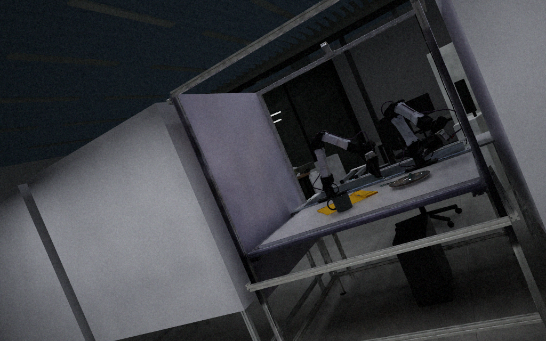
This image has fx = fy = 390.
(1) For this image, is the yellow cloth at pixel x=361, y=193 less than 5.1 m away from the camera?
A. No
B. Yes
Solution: B.
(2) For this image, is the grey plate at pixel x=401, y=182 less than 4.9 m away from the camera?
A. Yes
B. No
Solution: A.
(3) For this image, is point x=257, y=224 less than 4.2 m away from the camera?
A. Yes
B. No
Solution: A.
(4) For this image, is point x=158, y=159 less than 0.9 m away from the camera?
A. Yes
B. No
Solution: B.
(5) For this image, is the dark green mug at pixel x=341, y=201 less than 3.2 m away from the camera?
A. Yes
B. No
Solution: A.
